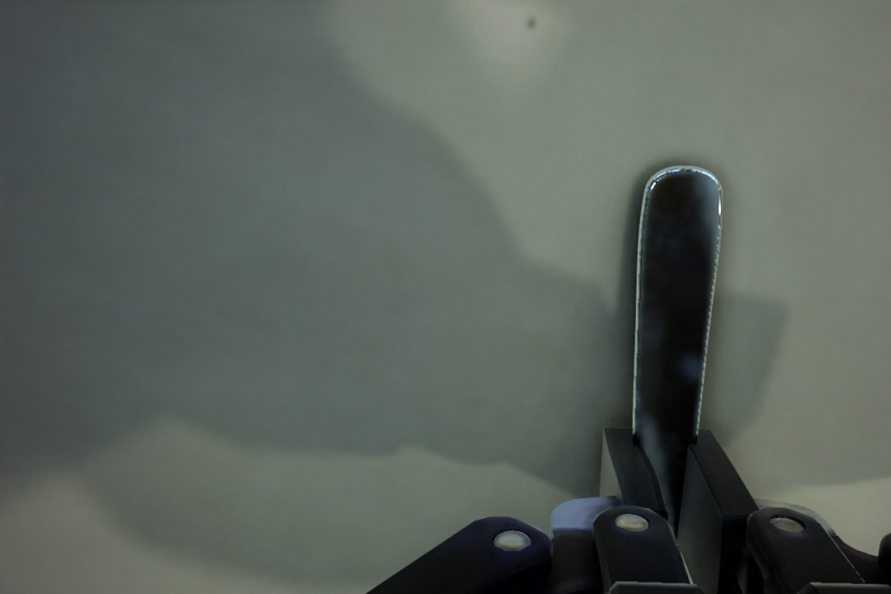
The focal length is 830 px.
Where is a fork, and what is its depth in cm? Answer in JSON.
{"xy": [662, 296], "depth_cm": 15.0}
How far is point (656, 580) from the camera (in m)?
0.109
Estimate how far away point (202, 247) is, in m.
0.153
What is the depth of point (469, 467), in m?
0.175
